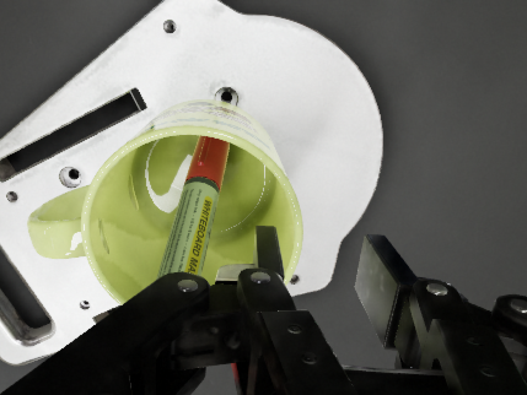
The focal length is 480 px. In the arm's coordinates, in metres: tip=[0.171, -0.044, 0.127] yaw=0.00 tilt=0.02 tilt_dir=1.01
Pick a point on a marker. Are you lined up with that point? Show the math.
Marker: pixel (188, 234)
Going straight down, the gripper lands at: (283, 174)
Offset right in the picture ≈ -0.047 m
Offset up in the picture ≈ -0.009 m
Picture right, in the arm's axes = (cos(yaw), sin(yaw)) = (cos(0.00), sin(0.00)) = (1.000, 0.000)
Picture up, in the arm's axes = (-sin(yaw), cos(yaw)) = (0.000, 1.000)
Move = offset right * picture right + offset up * picture up = -0.047 * (1.000, 0.000) + (-0.009) * (0.000, 1.000) = (-0.047, -0.009) m
New position = tip + move = (0.171, -0.044) + (-0.047, -0.009) = (0.124, -0.053) m
Distance to move = sqrt((-0.047)^2 + (-0.009)^2) = 0.048 m
Lined up (within 0.02 m)? 0.048 >= 0.02, so no
